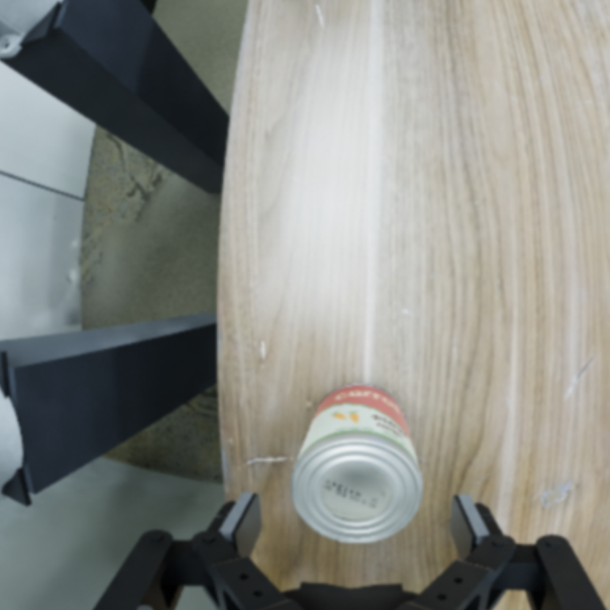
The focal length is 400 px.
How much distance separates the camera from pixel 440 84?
0.260 metres

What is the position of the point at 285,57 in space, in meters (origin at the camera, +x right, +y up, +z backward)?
(-0.021, 0.194, -0.277)

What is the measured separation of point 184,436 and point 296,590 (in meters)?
1.258

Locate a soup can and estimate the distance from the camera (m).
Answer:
[356, 425], 0.197 m

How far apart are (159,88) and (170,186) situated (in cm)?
67.3

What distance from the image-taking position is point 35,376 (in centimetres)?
36.7

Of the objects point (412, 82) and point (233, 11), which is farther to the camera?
point (233, 11)

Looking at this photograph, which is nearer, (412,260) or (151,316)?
(412,260)

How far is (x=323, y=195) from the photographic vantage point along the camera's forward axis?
27.8 centimetres

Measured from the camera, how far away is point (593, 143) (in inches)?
9.58

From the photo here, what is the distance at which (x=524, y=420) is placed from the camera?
0.872 feet

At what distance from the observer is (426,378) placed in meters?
0.275

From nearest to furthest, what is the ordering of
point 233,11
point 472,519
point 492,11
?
point 472,519, point 492,11, point 233,11

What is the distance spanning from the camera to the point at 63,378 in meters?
0.414

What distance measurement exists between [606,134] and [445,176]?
0.498 feet

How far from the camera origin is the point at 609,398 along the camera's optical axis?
25.4cm

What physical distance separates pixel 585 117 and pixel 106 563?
1161 millimetres

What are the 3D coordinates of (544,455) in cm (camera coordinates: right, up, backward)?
(17.9, -12.7, -26.4)
